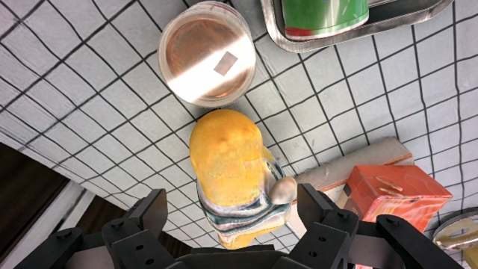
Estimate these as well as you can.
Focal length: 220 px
[request] How long would the yellow plush toy be if I held it up to a ruler? (Unit: mm)
[reply] 150 mm
[request] Quick one: depth of the yellow plush toy? (Unit: mm)
[reply] 235 mm
[request] What's the minimum gripper opening that fits around the yellow plush toy? (Unit: mm)
[reply] 101 mm
[request] What's the spatial distance between the yellow plush toy located at 228,201 and the round metal plate located at 455,224? (Unit: mm)
[reply] 503 mm
[request] What's the depth to the round metal plate? (Unit: mm)
[reply] 445 mm
